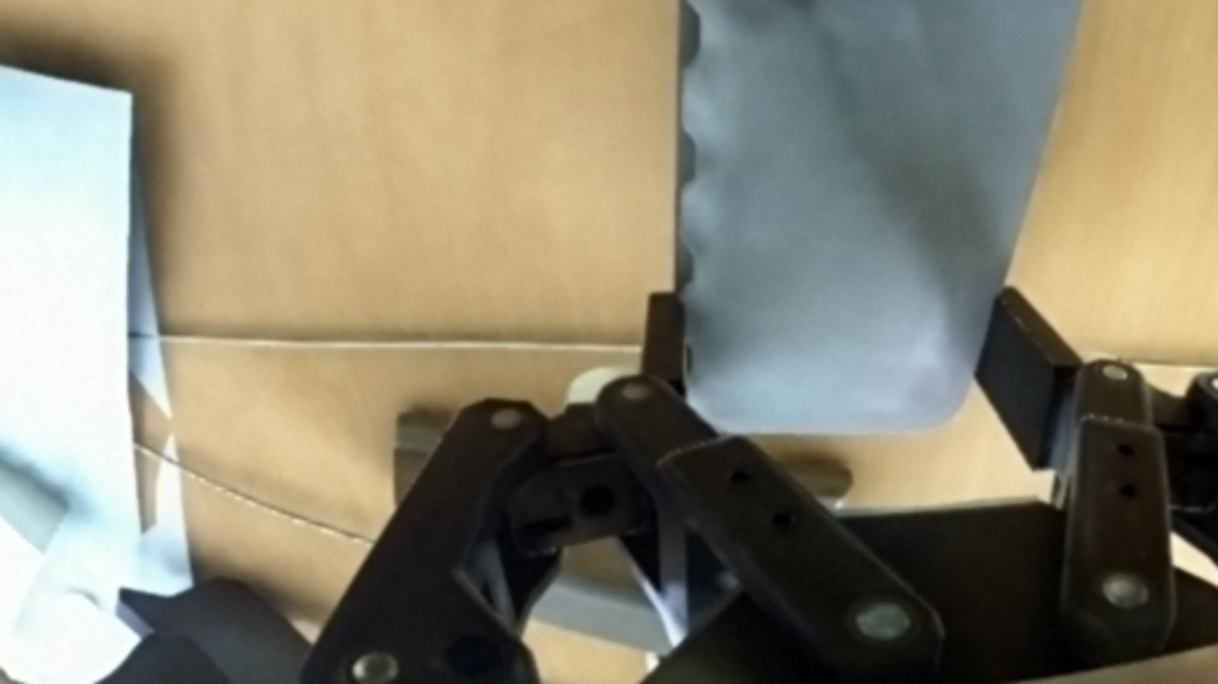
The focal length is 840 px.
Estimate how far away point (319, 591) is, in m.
0.289
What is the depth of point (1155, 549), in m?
0.080
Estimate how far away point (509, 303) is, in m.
0.213
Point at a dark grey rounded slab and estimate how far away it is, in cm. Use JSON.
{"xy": [870, 106], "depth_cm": 13.1}
